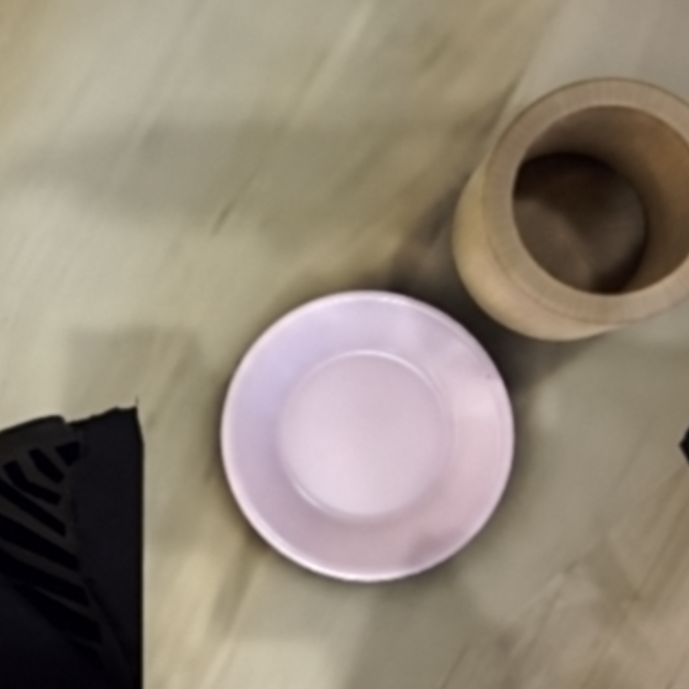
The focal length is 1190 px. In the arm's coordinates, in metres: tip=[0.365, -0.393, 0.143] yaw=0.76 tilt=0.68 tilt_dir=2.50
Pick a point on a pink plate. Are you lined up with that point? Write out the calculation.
Pink plate: pixel (366, 444)
Spot straight below the gripper: (371, 406)
Error right in the image ~ -0.002 m
Error up in the image ~ -0.011 m
Image right, in the arm's axes = (cos(yaw), sin(yaw)) = (cos(0.76), sin(0.76)) = (0.725, 0.689)
Image up, in the arm's axes = (-sin(yaw), cos(yaw)) = (-0.689, 0.725)
Move = error right * image right + error up * image up = -0.002 * (0.725, 0.689) + (-0.011) * (-0.689, 0.725) = (0.006, -0.009) m
Target = tip + move = (0.365, -0.393) + (0.006, -0.009) = (0.371, -0.402) m
Distance to move = sqrt(0.006**2 + (-0.009)**2) = 0.011 m
Lined up (within 0.02 m)? 0.011 < 0.02, so yes
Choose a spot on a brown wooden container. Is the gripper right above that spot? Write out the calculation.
Brown wooden container: pixel (583, 257)
Spot straight below the gripper: (371, 406)
Error right in the image ~ 0.057 m
Error up in the image ~ 0.041 m
Image right, in the arm's axes = (cos(yaw), sin(yaw)) = (cos(0.76), sin(0.76)) = (0.725, 0.689)
Image up, in the arm's axes = (-sin(yaw), cos(yaw)) = (-0.689, 0.725)
Move = error right * image right + error up * image up = 0.057 * (0.725, 0.689) + 0.041 * (-0.689, 0.725) = (0.013, 0.069) m
Target = tip + move = (0.365, -0.393) + (0.013, 0.069) = (0.378, -0.324) m
Distance to move = sqrt(0.013**2 + 0.069**2) = 0.070 m
Lined up (within 0.02 m)? 0.070 >= 0.02, so no
